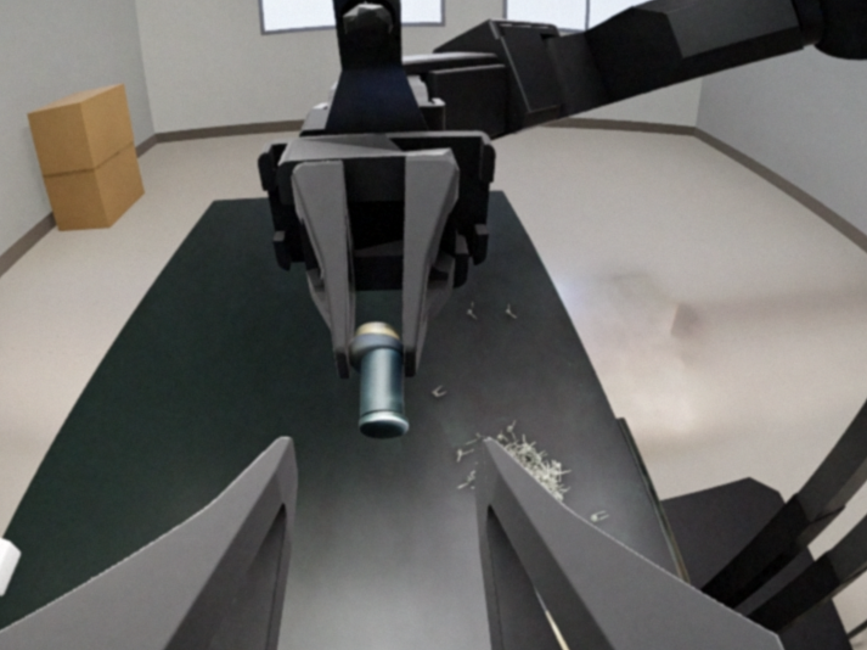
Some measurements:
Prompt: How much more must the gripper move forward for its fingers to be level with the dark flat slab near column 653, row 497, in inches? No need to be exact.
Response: 6 in or so.

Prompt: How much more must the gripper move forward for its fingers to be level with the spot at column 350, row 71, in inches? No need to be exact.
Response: 5 in or so.

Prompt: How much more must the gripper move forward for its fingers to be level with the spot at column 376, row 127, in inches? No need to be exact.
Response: 5 in or so.

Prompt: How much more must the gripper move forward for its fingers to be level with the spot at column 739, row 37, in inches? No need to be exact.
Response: 11 in or so.

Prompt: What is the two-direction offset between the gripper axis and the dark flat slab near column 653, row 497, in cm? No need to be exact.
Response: You'd move 24 cm right and 24 cm down.

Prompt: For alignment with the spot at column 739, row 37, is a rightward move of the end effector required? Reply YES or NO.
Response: YES.

